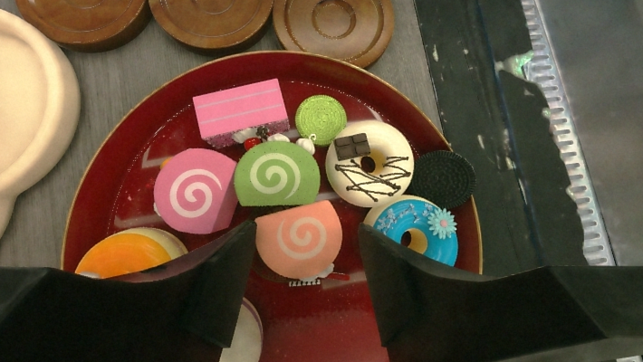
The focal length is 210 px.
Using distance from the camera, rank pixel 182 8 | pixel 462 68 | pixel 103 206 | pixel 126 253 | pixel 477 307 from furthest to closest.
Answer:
pixel 462 68 > pixel 182 8 > pixel 103 206 > pixel 126 253 > pixel 477 307

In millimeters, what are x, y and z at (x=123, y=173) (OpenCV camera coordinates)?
(-163, -6, 165)

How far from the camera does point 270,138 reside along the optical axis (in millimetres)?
149

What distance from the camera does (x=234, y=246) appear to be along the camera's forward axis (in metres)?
0.099

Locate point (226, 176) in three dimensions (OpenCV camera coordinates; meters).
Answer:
(-0.066, -0.003, 0.142)

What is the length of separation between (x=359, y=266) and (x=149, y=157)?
0.200m

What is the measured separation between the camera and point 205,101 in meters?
0.152

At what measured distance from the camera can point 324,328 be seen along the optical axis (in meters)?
0.171

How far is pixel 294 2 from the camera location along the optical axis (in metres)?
0.190

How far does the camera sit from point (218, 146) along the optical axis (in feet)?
0.564

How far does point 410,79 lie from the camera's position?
204 millimetres

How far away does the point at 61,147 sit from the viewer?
0.161m

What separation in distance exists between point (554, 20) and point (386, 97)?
20.8 centimetres

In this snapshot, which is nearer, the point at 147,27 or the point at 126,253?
the point at 126,253

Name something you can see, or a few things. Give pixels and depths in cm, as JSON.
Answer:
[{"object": "pink swirl cake roll", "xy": [189, 197], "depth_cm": 13.8}, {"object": "pink striped cake", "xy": [222, 126], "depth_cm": 15.2}, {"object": "white donut", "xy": [379, 143], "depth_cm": 15.9}, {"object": "green swirl cake roll", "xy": [277, 178], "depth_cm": 14.4}, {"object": "peach swirl cake roll", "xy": [311, 246], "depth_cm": 14.2}]

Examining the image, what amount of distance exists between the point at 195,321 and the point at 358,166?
12.5cm

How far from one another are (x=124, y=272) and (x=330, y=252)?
141 millimetres

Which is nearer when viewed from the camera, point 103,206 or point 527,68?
point 103,206
